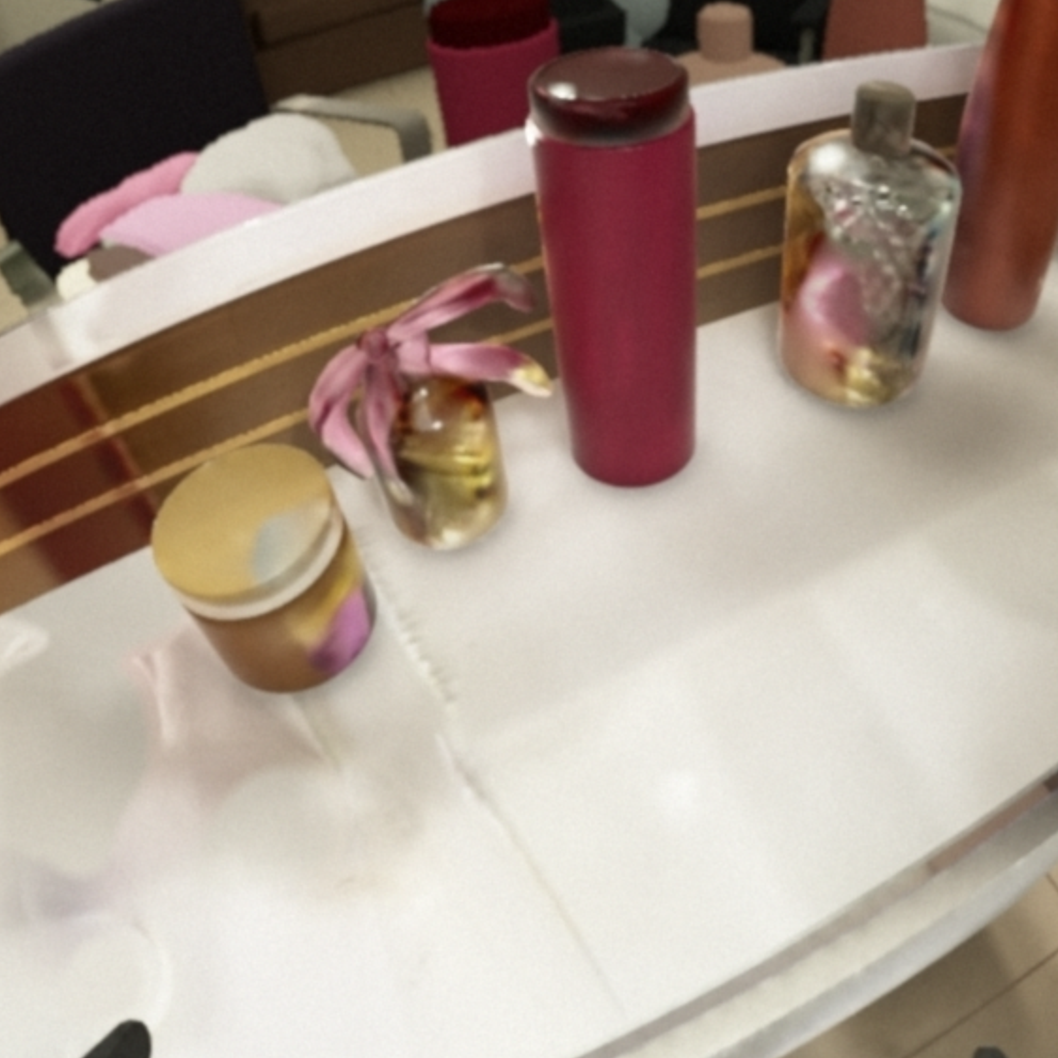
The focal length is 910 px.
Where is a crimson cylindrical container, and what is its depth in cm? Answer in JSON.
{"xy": [590, 238], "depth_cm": 32.1}
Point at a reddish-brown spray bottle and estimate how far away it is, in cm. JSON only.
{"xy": [993, 285], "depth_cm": 46.3}
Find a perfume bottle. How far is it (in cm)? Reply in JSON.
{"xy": [405, 441], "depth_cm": 35.2}
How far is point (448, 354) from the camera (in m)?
0.358
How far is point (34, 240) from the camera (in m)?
0.291
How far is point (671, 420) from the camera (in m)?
0.398
